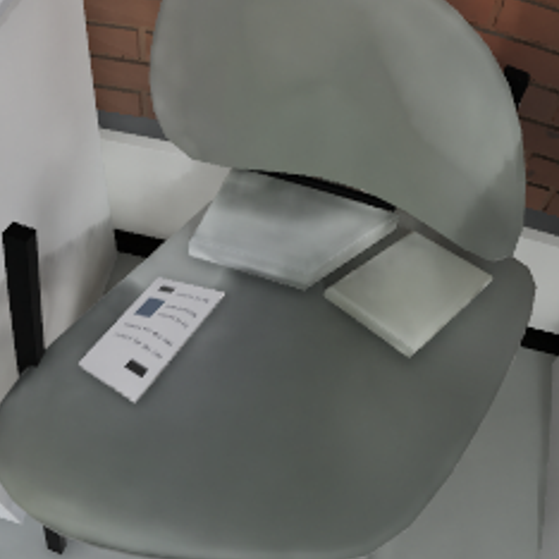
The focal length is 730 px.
The real-world width of the white printed card located at (142, 347) is close to 7.2 cm.
The depth of the white printed card located at (142, 347) is 77.5 cm.
